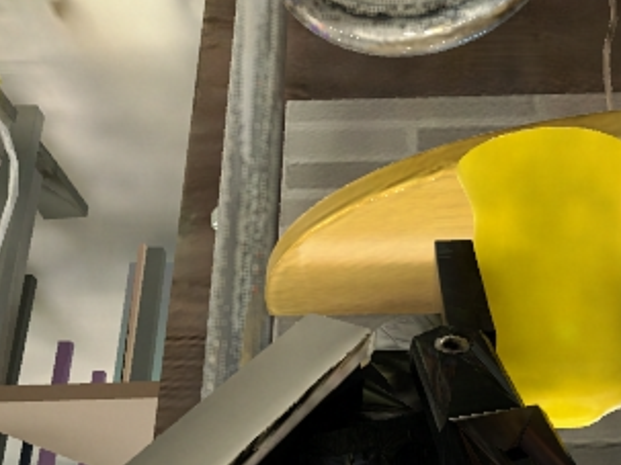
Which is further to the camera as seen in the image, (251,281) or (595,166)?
(251,281)

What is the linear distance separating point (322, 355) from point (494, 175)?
0.06 metres

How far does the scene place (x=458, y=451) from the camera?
9.6 cm

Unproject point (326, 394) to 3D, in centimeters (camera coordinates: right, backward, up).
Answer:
(0.2, -11.1, -2.0)

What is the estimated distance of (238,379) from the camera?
0.11m

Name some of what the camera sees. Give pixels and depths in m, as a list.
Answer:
- tap spout (390,35): 0.259 m

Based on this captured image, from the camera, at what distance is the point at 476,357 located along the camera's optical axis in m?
0.12

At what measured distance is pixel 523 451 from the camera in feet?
0.31

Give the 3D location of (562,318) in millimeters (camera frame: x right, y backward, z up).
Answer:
(41, -139, -14)

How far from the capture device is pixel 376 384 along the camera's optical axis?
4.90 inches

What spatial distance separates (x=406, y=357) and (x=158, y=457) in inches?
1.82

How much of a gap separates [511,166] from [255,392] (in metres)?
0.07

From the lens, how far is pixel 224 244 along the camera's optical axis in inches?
13.71

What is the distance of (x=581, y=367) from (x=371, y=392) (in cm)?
3.7

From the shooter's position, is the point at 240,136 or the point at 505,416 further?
the point at 240,136

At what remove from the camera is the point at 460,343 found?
0.12m

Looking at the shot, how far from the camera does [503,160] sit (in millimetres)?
154
